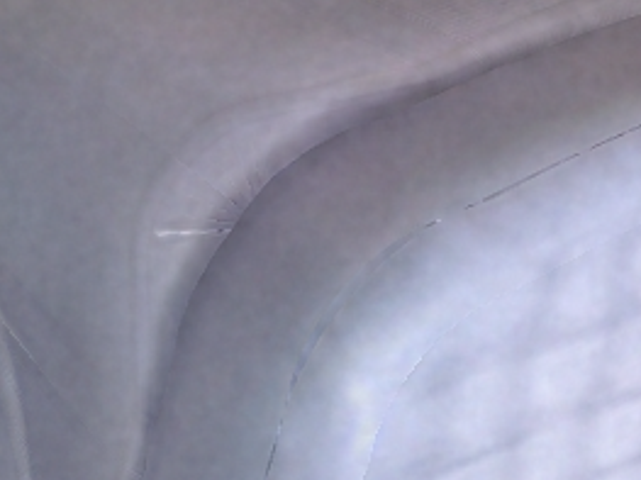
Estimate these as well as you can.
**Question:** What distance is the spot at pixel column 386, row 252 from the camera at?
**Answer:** 18.1 centimeters, roughly.

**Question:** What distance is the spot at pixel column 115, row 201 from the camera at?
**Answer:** 19.3 centimeters, roughly.

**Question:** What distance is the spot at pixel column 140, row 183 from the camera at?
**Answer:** 19.0 centimeters, roughly.

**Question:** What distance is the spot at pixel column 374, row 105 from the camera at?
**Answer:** 20.8 centimeters, roughly.

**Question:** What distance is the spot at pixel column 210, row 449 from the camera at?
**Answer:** 19.4 centimeters, roughly.

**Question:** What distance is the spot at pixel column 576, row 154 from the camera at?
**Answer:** 20.1 centimeters, roughly.

